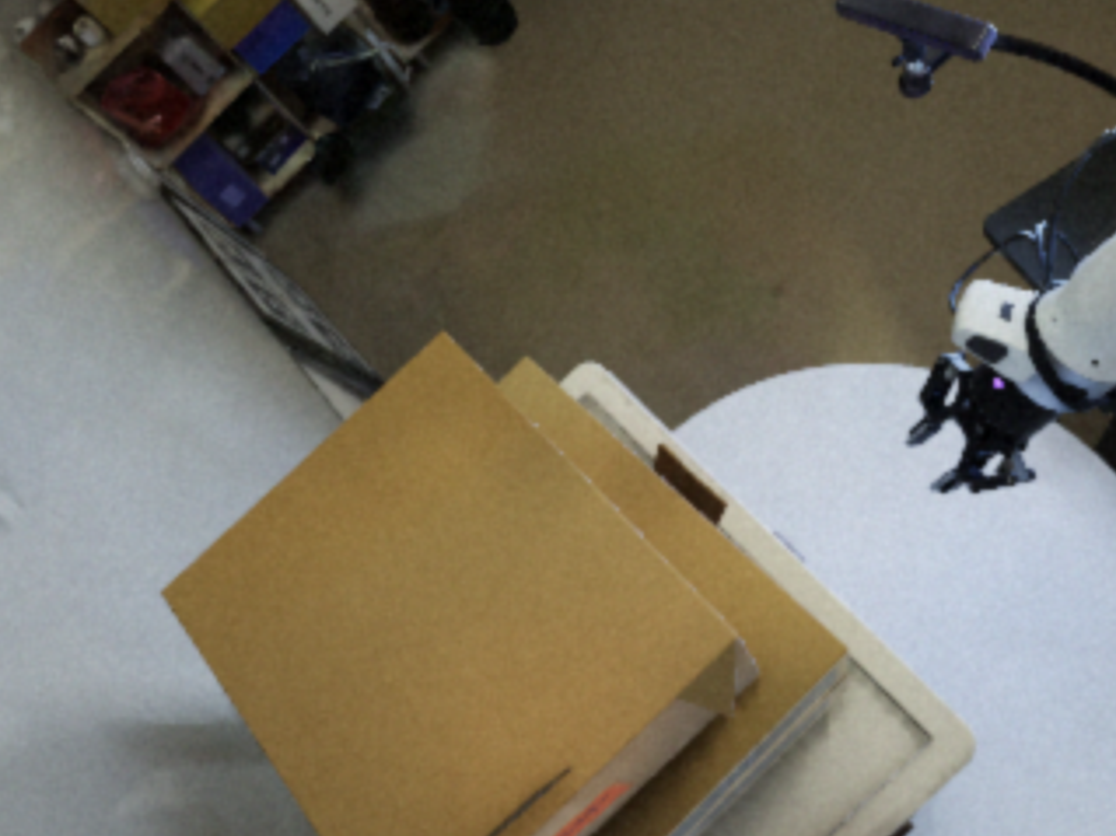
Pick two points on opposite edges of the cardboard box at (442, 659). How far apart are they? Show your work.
True size ~ 27.8 cm
Edge pixels: (279, 482), (598, 827)
Size in pixels = sqrt((598 - 279)**2 + (827 - 482)**2) = 470 px
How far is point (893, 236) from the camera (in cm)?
255.4
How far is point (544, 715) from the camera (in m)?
0.548
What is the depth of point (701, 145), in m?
2.819
